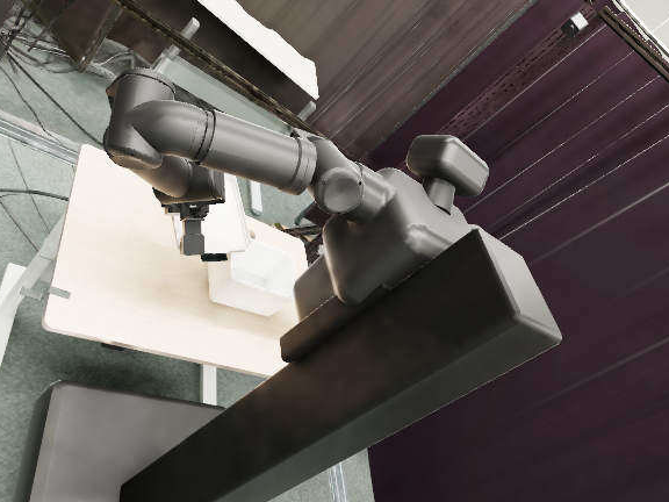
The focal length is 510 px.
How far from the camera would you say the spot at x=277, y=266 is (centimetres)?
Answer: 161
What's the range from the camera to the spot at x=98, y=13 (centimetres)?
Answer: 246
The spot at x=409, y=142 or the spot at x=193, y=50: which one is farther away from the camera?
Answer: spot at x=409, y=142
Determine whether the spot at x=510, y=127 or the spot at x=608, y=278 is closer to the camera.
Answer: spot at x=608, y=278
i need the depth for the spot at x=491, y=420
Give it in centimetres.
Answer: 211
